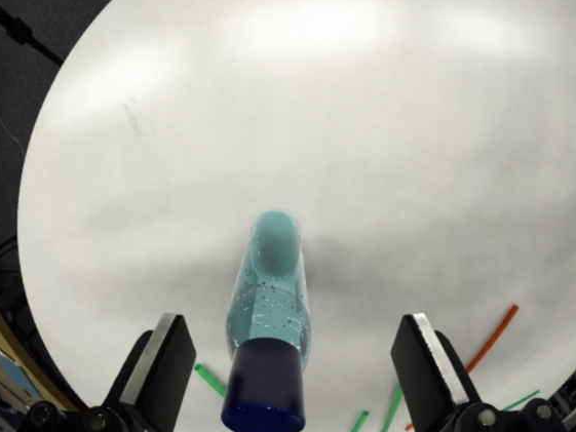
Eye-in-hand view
- How long would a straight line from the orange straw located at [489, 343] to the spot at pixel [170, 124] be (centimeters)?
- 35.1 cm
- does the blue sanitizer bottle located at [280, 316] sit closer to the lens than the orange straw located at [489, 343] does
Write 1 for yes and 0 for no.
- 1
- Give the depth of the spot at pixel [448, 267] relative to the camera. [centimeters]
- 17.2 cm
- I'm checking: the spot at pixel [118, 44] further than 20 cm from the camera? Write 1 for yes and 0 for no.
- 0
- What's the camera depth reading for the spot at pixel [522, 155] (centimeters)?
- 14.0 cm
- For this image, determine the depth of the spot at pixel [237, 36]. [centimeters]
- 12.0 cm
- Report the depth value at the spot at pixel [66, 216]. [centimeters]
- 15.6 cm
